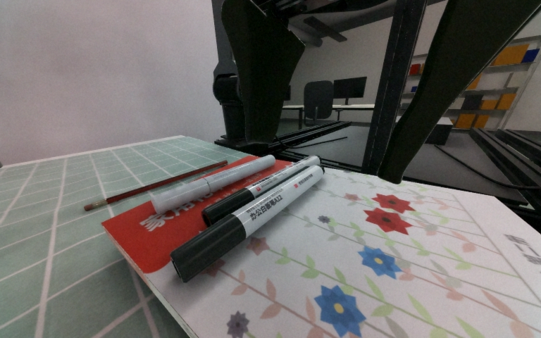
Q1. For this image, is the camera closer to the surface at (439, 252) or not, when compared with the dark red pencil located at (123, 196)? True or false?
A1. True.

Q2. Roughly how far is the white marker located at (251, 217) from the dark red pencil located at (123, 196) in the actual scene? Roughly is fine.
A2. 20 cm.

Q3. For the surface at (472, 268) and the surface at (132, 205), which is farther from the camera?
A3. The surface at (132, 205).

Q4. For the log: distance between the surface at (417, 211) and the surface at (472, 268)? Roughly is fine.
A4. 4 cm.

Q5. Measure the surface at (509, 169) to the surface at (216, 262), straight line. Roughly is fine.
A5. 60 cm.

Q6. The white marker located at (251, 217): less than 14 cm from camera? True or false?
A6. True.

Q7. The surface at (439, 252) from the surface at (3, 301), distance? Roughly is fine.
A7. 25 cm.

